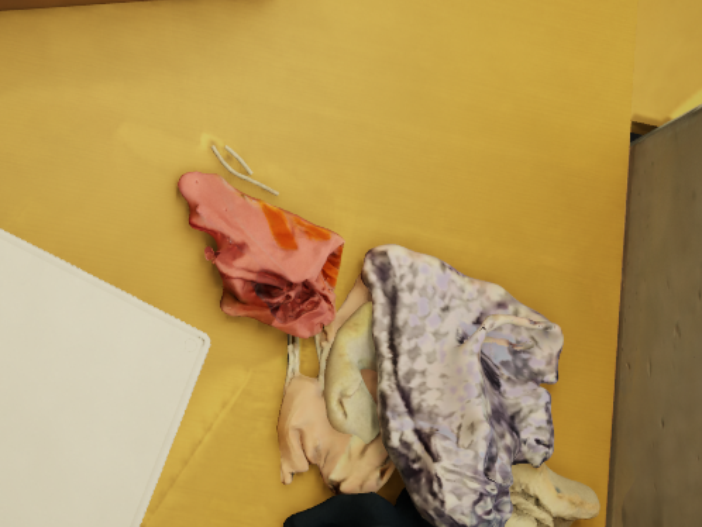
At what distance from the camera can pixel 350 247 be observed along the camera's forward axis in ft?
15.07

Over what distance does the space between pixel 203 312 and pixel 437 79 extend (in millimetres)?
397

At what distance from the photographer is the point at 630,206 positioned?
4744 mm

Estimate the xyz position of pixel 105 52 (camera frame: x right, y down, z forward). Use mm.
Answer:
(-259, -222, 4530)

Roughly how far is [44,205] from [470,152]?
50.2cm

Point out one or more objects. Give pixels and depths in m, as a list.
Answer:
- rectangular container (7, 400): 4.221 m
- patterned clothing (470, 412): 4.442 m
- pink cloth (253, 250): 4.474 m
- peach cloth (296, 417): 4.490 m

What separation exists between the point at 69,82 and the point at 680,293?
2.257 ft

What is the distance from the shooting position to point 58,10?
14.826ft

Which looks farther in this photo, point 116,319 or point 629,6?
point 629,6

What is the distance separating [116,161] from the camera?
4505mm

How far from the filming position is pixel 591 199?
473.0 cm

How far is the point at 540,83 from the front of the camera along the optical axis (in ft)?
15.54

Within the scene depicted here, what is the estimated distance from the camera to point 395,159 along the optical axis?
4641 millimetres

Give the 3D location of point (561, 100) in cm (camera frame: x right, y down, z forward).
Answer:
(23.2, -17.9, 474.4)

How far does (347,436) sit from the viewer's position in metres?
4.50

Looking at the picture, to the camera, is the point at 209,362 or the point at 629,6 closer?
the point at 209,362

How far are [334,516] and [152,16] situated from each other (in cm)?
56.8
